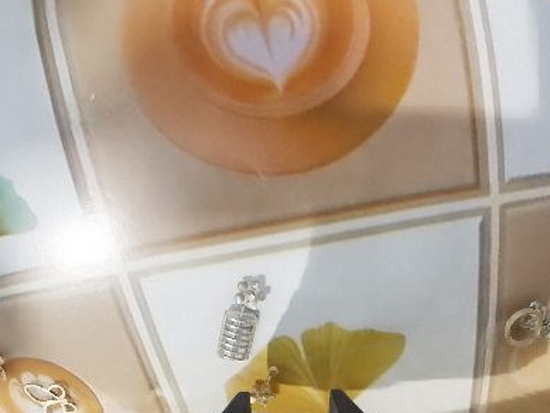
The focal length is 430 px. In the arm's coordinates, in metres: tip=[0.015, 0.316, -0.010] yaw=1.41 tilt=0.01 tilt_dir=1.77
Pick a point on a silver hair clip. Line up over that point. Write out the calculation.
Silver hair clip: at (252, 303)
Where the gripper would land: (288, 376)
Gap right in the image ≈ -0.008 m
Gap up in the image ≈ 0.027 m
Image right, in the arm's axes = (cos(yaw), sin(yaw)) = (cos(1.41), sin(1.41)) = (0.160, 0.987)
Image up, in the arm's axes = (-sin(yaw), cos(yaw)) = (-0.987, 0.160)
Move = gap right · image right + gap up · image up = -0.008 · (0.160, 0.987) + 0.027 · (-0.987, 0.160) = (-0.028, -0.004) m
Goal = tip + move = (0.015, 0.316) + (-0.028, -0.004) = (-0.013, 0.312) m
Distance to move = √((-0.028)² + (-0.004)²) = 0.028 m
Lined up already (within 0.02 m)? 0.028 ≥ 0.02, so no
